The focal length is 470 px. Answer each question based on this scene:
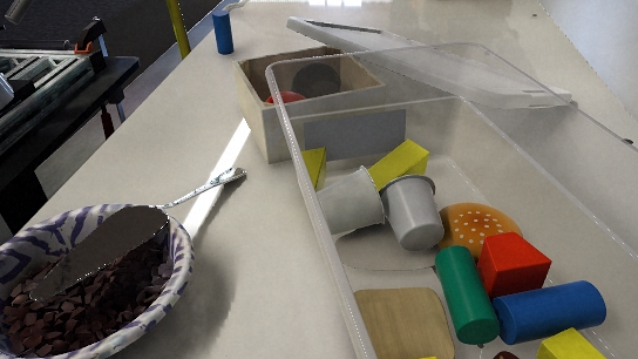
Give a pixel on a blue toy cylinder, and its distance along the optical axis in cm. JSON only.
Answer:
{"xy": [547, 317], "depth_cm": 28.8}

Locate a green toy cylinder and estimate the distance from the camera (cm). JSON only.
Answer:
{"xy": [456, 290], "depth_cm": 30.8}

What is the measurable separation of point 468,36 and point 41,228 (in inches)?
26.29

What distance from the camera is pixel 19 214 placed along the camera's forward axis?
0.80 metres

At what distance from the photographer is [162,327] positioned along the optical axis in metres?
0.33

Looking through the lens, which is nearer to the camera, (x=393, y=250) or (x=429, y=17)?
(x=393, y=250)

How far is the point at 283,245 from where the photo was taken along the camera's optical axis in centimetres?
38.7

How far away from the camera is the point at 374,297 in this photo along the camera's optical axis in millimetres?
323

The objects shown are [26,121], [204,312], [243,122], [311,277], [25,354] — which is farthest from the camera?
[26,121]

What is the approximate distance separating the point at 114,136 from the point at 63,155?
180.9 cm

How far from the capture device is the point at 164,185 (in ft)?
1.50

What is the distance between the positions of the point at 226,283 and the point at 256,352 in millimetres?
66

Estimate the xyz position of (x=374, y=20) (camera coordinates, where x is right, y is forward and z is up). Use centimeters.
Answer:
(10.1, 84.2, 28.8)

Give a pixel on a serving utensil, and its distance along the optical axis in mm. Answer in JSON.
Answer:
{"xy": [119, 232], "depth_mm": 340}

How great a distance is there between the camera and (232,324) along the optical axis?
1.071ft

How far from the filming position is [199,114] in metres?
0.57

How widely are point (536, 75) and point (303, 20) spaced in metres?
0.33

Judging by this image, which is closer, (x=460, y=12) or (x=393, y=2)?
(x=460, y=12)

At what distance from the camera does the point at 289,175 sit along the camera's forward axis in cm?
46.6

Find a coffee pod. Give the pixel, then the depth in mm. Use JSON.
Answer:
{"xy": [399, 194], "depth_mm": 362}

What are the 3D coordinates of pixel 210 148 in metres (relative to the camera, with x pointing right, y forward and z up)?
(-0.118, 0.510, 0.034)
